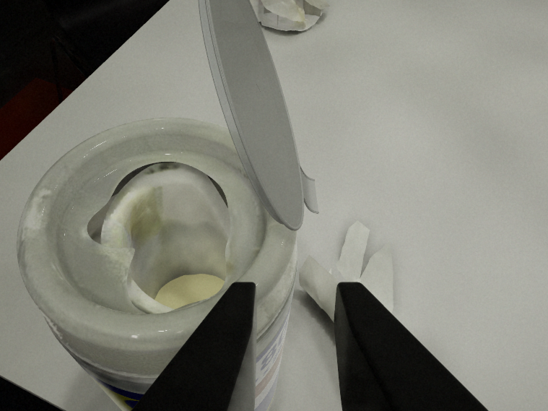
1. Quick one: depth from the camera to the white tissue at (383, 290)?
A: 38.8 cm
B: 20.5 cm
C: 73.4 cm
A: 38.8 cm
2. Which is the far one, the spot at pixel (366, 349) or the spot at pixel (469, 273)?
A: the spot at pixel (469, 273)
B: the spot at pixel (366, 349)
A: the spot at pixel (469, 273)
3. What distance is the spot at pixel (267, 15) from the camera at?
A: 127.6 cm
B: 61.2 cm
B: 61.2 cm
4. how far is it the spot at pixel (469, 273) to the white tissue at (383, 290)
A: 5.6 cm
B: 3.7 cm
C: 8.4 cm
C: 8.4 cm
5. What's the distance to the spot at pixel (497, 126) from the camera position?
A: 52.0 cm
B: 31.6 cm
A: 52.0 cm
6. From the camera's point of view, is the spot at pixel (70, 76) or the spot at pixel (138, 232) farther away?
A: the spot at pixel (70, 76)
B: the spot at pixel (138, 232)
A: the spot at pixel (70, 76)
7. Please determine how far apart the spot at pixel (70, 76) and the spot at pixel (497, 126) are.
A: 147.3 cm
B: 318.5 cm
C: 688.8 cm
A: 147.3 cm
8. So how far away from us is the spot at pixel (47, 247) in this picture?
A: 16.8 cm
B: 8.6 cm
A: 16.8 cm
